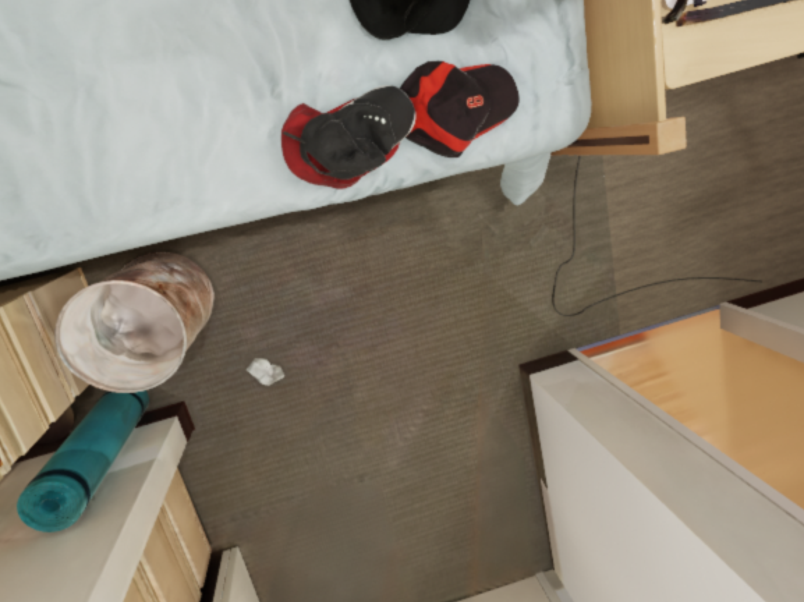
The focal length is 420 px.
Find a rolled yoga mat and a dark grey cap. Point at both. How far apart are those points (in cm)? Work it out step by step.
Rolled yoga mat: at (63, 482), depth ≈ 124.2 cm
Dark grey cap: at (335, 145), depth ≈ 82.3 cm
Difference in the image plane ≈ 123.3 cm
Depth difference = 124.2 − 82.3 = 41.9 cm
Distance = √(difference in the image plane² + depth difference²) = √(123.3² + 41.9²) = 130.2 cm
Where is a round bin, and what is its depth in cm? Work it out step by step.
Pixel: (127, 310)
Edges: (109, 274), (169, 377)
Span in the image = √((169 − 109)² + (377 − 274)²) = 119 px
Real span ≈ 39.0 cm
Distance from the camera = focal length × real span / span in the image = 420 × 39.0 / 119 = 137.6 cm
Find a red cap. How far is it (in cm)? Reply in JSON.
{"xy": [290, 151], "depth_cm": 87.0}
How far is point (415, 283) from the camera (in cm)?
187.8
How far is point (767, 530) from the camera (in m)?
1.104
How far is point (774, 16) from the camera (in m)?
0.986
